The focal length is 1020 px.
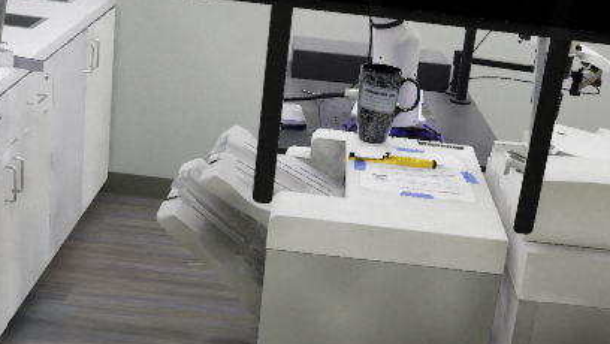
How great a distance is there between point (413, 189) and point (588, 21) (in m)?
0.597

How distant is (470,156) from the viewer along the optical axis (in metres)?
2.146

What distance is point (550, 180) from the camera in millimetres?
1621

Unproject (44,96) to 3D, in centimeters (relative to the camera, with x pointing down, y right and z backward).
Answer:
(-22.7, -78.4, -313.7)

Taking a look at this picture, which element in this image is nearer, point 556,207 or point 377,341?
point 556,207

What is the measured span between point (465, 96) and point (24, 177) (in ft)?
4.395

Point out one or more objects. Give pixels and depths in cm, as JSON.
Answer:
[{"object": "yellow desoldering pump", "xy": [410, 162], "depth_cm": 201.3}, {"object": "white cabinet", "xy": [71, 59], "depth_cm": 352.3}, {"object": "white paper sheet", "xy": [438, 178], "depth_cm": 197.5}, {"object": "black patterned mug", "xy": [383, 88], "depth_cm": 209.9}]

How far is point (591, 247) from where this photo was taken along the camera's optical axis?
1.651m

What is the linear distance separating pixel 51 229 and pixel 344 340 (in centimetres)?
198.7

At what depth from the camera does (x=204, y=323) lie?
3414 mm

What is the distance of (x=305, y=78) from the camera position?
9.879 ft

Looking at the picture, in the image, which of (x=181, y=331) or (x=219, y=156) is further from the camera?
(x=181, y=331)

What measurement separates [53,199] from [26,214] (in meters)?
0.310

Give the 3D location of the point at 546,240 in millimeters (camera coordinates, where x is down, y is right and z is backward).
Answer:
(112, 396, -1651)

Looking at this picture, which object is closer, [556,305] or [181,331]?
[556,305]

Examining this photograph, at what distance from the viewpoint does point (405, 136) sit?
2504mm

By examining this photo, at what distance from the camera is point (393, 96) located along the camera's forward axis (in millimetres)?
2116

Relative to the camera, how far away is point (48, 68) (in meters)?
3.260
